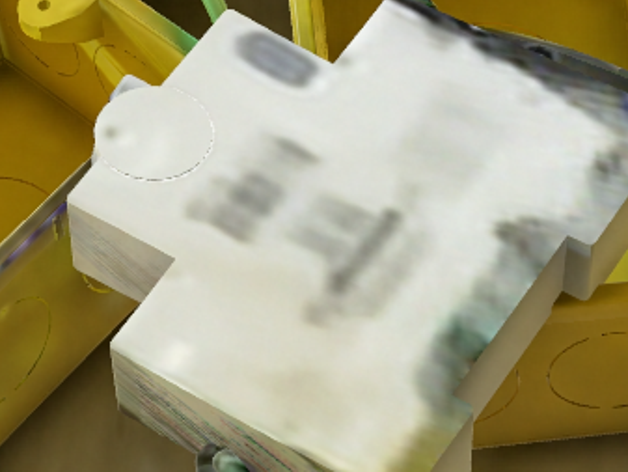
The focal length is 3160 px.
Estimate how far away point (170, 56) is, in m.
0.490
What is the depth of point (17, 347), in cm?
48.4
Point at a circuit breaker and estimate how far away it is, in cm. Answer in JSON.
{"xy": [341, 299], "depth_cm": 44.3}
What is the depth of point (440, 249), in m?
0.449
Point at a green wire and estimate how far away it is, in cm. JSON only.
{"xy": [213, 2], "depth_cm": 50.2}
